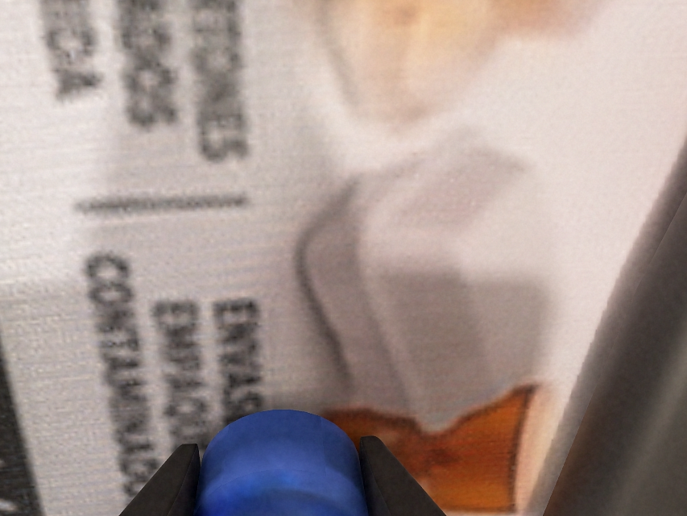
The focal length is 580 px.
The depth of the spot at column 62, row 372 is 9.7 centimetres.
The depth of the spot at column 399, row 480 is 8.5 centimetres.
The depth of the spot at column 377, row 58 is 8.4 centimetres.
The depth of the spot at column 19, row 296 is 9.1 centimetres.
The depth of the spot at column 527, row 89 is 8.7 centimetres.
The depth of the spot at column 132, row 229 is 8.9 centimetres.
